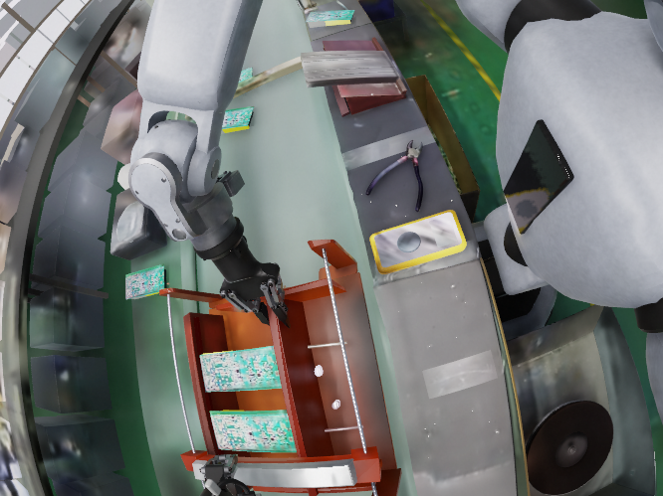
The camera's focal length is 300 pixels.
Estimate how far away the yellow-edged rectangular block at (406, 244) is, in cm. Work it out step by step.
Physical span ~ 17.2 cm
Edges: (374, 255), (461, 228)
Span in the image = sqrt((461 - 374)**2 + (255 - 228)**2) = 91 px
Depth = focal length * physical span / span in the image = 300 * 17.2 / 91 = 56.7 cm
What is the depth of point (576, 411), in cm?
50.5
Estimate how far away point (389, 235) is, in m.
0.568
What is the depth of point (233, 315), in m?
0.600
